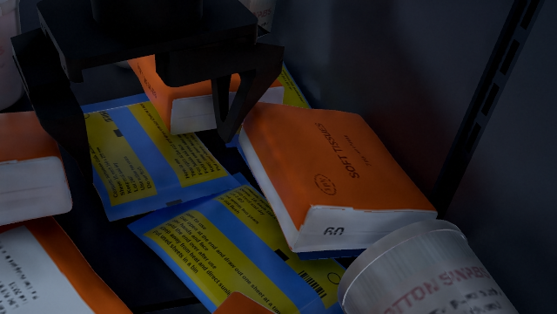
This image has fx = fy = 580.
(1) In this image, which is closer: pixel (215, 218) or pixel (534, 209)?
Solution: pixel (534, 209)
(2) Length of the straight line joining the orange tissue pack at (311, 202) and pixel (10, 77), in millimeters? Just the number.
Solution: 253
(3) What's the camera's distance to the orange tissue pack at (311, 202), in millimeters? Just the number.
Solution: 298
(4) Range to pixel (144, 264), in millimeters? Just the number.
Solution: 334
